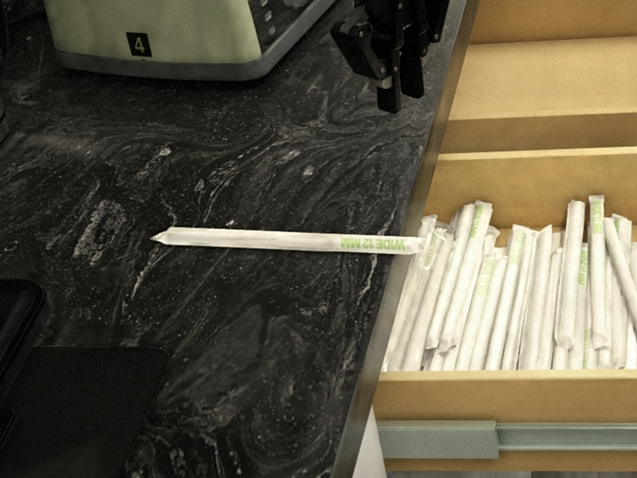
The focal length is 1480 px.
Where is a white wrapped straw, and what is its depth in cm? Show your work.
Pixel: (350, 240)
Opposite edges: (155, 235), (424, 246)
Apparent span = sqrt((424 - 155)^2 + (246 - 235)^2) = 269 px
True span ≈ 23.9 cm
Distance from the camera = focal length * true span / apparent span = 1480 * 23.9 / 269 = 131.5 cm
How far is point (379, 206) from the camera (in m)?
1.285
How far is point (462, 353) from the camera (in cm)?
129.4
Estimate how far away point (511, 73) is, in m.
1.787
